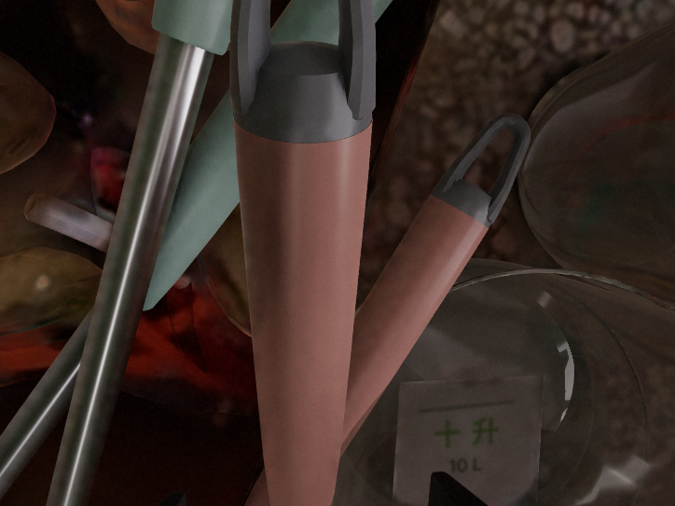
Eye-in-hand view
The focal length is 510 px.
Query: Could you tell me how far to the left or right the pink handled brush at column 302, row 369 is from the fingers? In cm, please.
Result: left by 0.1 centimeters
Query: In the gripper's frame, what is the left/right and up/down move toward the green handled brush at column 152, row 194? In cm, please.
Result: left by 4.6 centimeters, up by 5.3 centimeters
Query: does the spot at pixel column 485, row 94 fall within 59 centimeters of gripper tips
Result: yes
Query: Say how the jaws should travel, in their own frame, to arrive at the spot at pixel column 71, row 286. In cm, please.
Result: left by 11.7 centimeters, down by 1.0 centimeters, forward by 16.2 centimeters
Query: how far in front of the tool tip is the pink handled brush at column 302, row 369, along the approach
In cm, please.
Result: about 2.1 centimeters
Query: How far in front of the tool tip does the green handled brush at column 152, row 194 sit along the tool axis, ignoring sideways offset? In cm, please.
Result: about 7.2 centimeters
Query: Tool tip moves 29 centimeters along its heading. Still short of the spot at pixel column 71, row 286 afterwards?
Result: no
